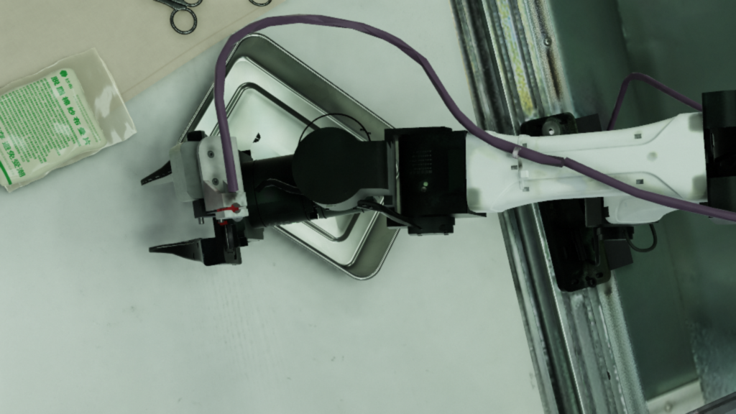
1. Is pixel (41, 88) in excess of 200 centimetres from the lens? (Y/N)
N
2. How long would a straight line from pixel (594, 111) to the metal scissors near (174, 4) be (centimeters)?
Looks like 51.4 centimetres.
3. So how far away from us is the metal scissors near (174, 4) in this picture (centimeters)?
Close to 96.8 centimetres.
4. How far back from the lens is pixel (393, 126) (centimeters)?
About 107.1 centimetres.
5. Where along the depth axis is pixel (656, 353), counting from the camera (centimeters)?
It's roughly 120.5 centimetres from the lens.
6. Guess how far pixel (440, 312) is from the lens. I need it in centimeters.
I'd estimate 107.7 centimetres.
